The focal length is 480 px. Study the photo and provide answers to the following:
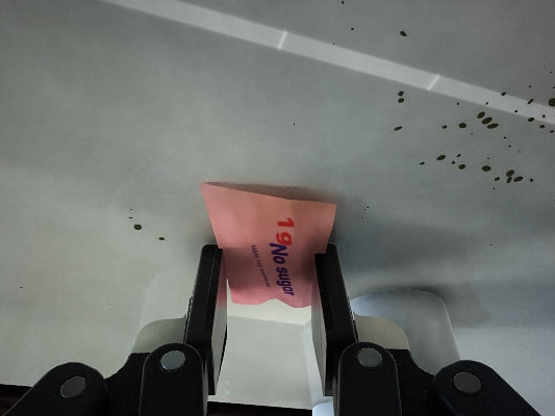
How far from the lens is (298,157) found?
109 millimetres

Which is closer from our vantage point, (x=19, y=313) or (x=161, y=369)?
(x=161, y=369)

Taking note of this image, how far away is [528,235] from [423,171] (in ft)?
0.149

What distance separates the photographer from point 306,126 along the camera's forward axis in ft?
0.331

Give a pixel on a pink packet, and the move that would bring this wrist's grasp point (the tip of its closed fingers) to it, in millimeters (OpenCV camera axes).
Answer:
(278, 237), offset (2, -11, -17)

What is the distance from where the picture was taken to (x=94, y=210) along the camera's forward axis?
0.124 m

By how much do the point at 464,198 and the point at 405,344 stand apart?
0.040 m

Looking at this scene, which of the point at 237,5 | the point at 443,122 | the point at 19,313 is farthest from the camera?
the point at 19,313

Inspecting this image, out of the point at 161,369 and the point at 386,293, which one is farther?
the point at 386,293

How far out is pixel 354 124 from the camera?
101 mm

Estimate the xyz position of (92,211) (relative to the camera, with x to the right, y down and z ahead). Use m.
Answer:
(-0.048, 0.001, 0.124)

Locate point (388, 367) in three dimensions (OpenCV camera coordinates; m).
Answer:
(0.022, 0.032, 0.098)

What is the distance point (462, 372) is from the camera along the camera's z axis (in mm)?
96

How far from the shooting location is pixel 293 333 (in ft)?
0.630

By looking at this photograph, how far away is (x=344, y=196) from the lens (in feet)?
0.394

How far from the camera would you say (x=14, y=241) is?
13.6cm

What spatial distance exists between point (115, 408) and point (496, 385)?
0.247ft

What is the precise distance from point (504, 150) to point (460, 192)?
0.052 ft
